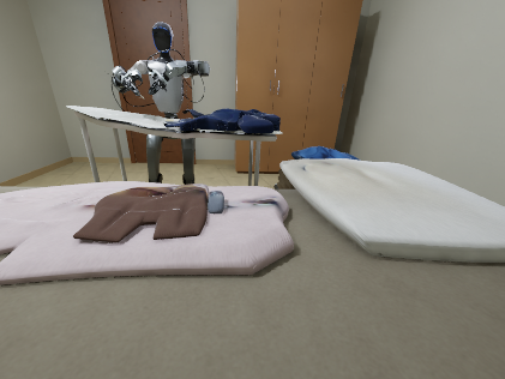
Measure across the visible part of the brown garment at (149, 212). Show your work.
Real span ~ 31.3 cm
Edge pixels: (92, 216), (207, 209)
Span in pixels = sqrt((207 - 92)**2 + (216 - 209)**2) = 115 px
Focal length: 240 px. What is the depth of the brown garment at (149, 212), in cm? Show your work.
Depth = focal length * real span / span in pixels = 240 * 31.3 / 115 = 65.3 cm
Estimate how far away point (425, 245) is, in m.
0.60
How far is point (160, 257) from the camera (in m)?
0.54
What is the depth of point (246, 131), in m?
1.00
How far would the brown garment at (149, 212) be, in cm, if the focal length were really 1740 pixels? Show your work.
Depth = focal length * real span / span in pixels = 1740 * 31.3 / 115 = 473.6 cm
